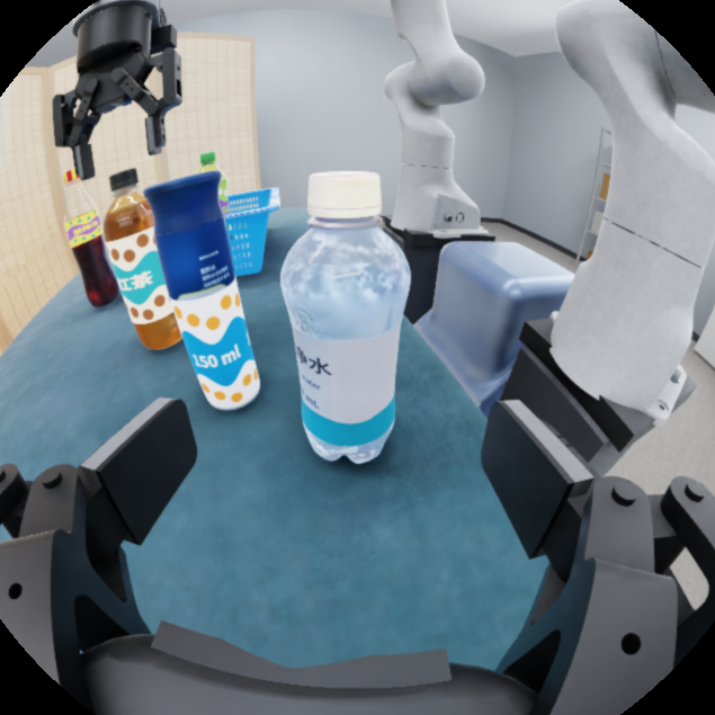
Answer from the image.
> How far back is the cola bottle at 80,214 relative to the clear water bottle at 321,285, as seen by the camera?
17.5 cm
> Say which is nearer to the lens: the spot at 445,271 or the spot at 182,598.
the spot at 182,598
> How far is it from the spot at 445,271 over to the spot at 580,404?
34.2 cm
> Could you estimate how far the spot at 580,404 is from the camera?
23.0 cm
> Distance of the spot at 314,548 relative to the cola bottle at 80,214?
52.8 cm
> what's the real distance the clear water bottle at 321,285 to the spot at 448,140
56.8 cm
